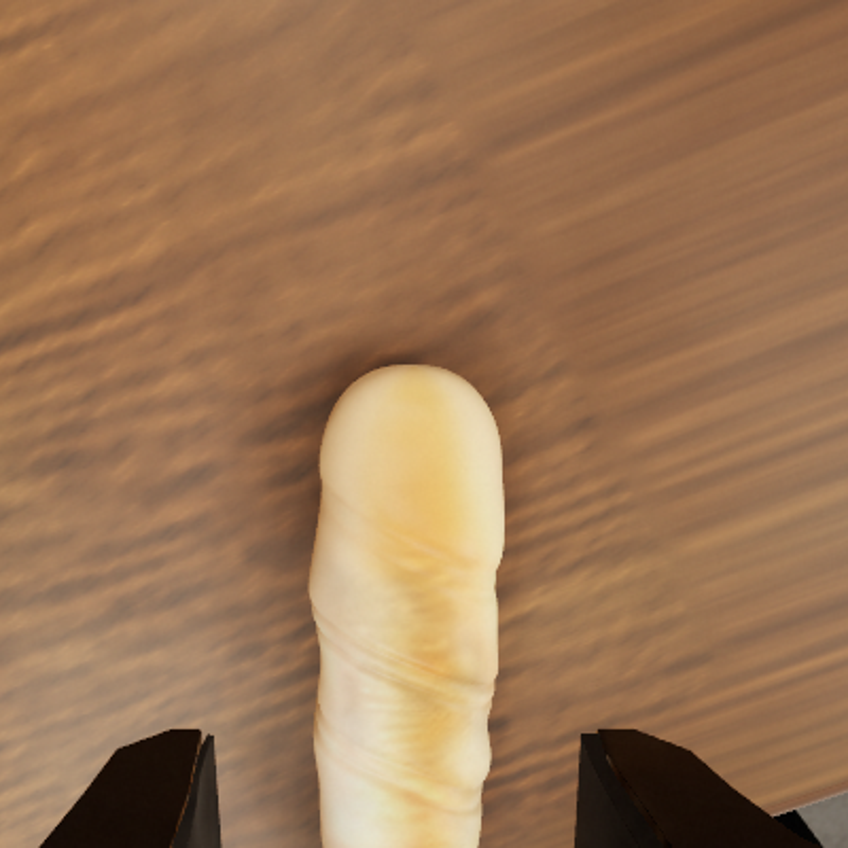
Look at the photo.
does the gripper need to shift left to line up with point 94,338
Yes
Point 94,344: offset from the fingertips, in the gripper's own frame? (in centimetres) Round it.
5 cm to the left; 6 cm up; 5 cm forward
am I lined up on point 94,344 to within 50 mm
No
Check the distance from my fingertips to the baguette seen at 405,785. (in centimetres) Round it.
3 cm
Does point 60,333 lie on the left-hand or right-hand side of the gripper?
Left
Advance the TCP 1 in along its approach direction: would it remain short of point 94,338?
Yes
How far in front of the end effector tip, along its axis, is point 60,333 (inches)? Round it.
2 in
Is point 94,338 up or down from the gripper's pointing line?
Up
